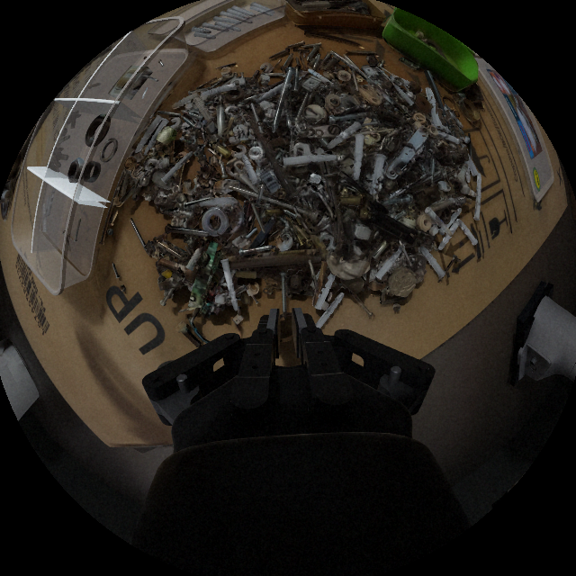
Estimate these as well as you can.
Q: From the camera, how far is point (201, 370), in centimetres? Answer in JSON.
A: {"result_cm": 8.5}
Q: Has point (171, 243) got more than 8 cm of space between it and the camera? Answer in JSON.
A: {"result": true}
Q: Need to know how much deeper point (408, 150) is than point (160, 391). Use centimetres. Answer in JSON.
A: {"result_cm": 5.8}
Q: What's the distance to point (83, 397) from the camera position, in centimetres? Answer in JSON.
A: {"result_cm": 21.8}
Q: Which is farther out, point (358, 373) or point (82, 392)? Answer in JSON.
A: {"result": "point (82, 392)"}
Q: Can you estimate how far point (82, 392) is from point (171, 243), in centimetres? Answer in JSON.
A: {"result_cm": 37.6}
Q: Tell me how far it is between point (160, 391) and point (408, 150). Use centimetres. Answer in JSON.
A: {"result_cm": 22.3}
